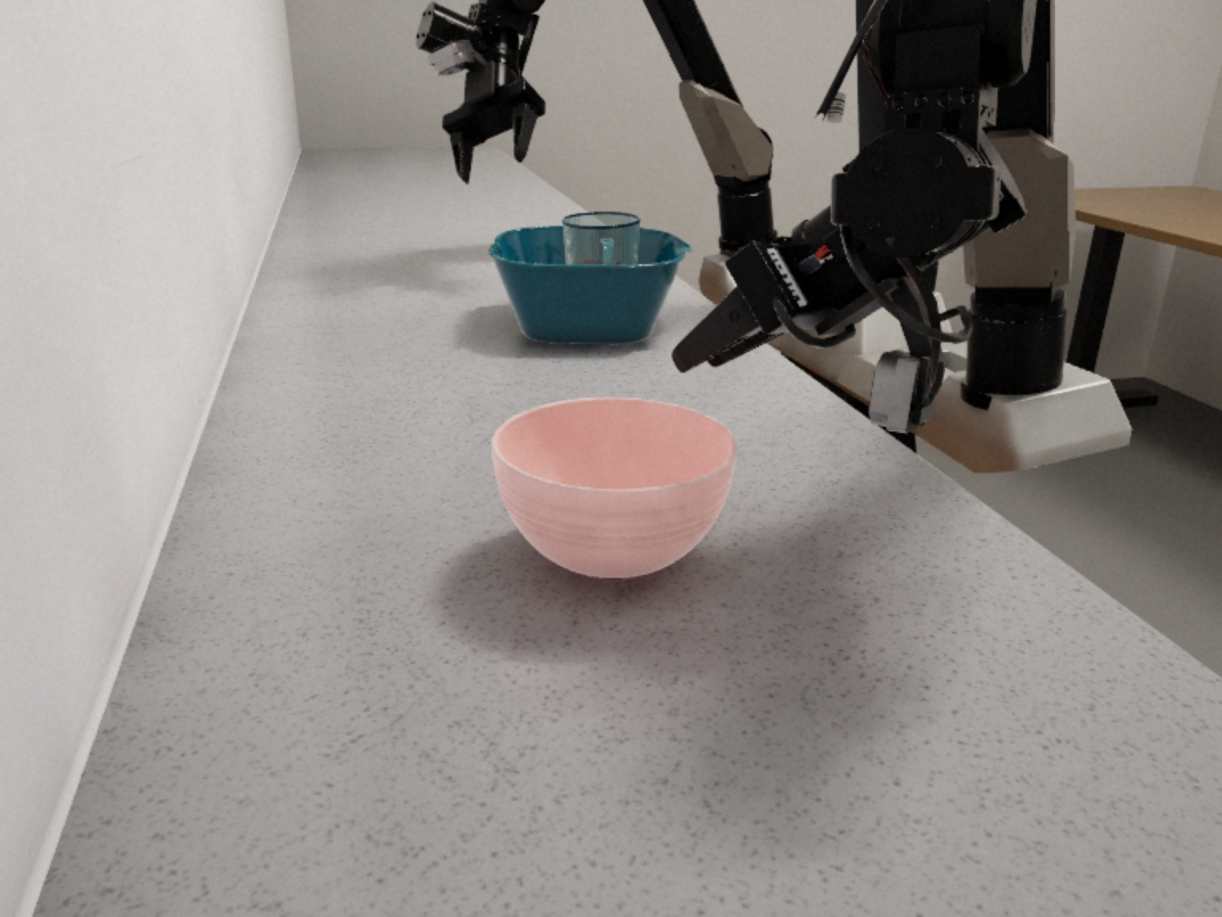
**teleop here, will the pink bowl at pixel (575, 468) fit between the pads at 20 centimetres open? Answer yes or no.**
Yes.

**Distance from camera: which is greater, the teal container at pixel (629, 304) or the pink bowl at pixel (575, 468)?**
The teal container.

